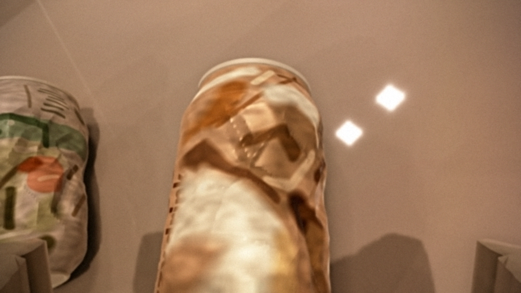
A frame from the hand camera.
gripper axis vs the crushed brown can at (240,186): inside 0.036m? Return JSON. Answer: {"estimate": true}
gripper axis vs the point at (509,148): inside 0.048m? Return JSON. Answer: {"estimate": false}
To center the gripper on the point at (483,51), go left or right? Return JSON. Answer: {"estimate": "right"}
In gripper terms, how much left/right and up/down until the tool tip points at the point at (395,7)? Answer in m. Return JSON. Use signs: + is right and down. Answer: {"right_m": 0.083, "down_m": -0.098}
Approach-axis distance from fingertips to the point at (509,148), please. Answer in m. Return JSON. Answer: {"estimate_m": 0.053}
